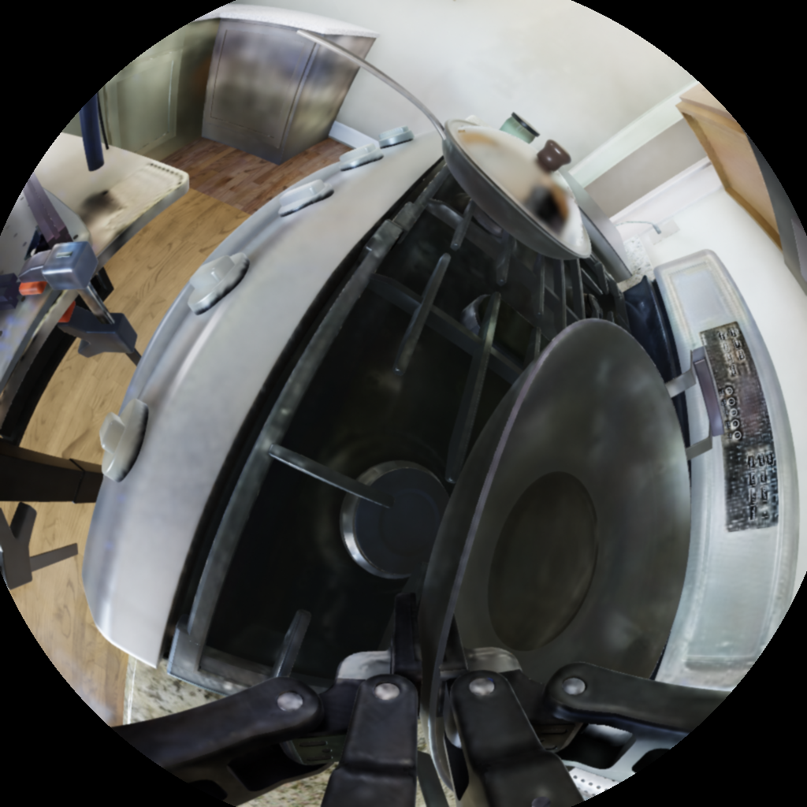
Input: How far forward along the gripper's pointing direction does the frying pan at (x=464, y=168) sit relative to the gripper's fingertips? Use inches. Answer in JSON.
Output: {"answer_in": 6.0}
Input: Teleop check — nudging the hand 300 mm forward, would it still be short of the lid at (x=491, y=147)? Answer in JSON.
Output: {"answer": false}
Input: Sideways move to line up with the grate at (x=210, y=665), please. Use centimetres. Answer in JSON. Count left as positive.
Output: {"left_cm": 11.5}
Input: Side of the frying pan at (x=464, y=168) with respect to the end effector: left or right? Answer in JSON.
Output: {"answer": "right"}
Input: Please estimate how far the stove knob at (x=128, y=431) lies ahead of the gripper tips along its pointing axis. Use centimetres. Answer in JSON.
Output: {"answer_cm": 2.9}
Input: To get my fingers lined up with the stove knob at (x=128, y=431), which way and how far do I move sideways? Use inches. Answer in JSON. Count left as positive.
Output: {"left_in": 6.1}
